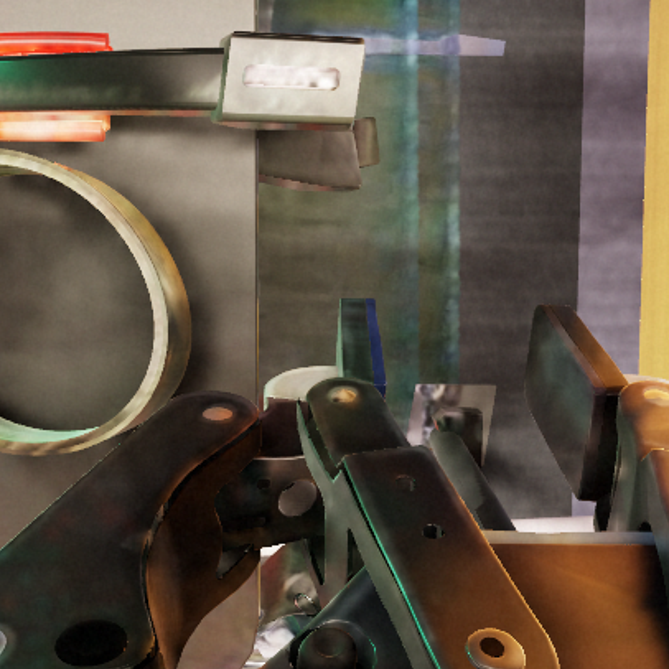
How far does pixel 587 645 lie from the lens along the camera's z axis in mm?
87

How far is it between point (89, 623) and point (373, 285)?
102.1 centimetres

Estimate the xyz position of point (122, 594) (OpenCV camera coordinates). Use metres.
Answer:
(-0.021, 0.026, 0.087)

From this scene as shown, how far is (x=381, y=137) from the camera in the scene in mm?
1068

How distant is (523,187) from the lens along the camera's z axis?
3.548 feet

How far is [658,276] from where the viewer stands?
0.249m

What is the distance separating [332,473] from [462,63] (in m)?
1.019

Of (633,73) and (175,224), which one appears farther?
(633,73)

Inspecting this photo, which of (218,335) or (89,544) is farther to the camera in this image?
(218,335)

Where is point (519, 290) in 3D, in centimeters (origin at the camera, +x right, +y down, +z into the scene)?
(24.1, -5.7, 110.3)

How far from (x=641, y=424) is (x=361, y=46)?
0.372 feet

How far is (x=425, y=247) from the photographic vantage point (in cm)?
109.1

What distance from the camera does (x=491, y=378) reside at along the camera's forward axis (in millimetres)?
1120

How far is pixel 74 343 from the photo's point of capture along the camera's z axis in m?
0.252

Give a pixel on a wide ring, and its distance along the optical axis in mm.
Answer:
(165, 368), 231 mm

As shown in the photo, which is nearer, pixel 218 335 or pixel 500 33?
pixel 218 335

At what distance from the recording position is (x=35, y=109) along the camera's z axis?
0.212 metres

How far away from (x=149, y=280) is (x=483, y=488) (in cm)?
70.6
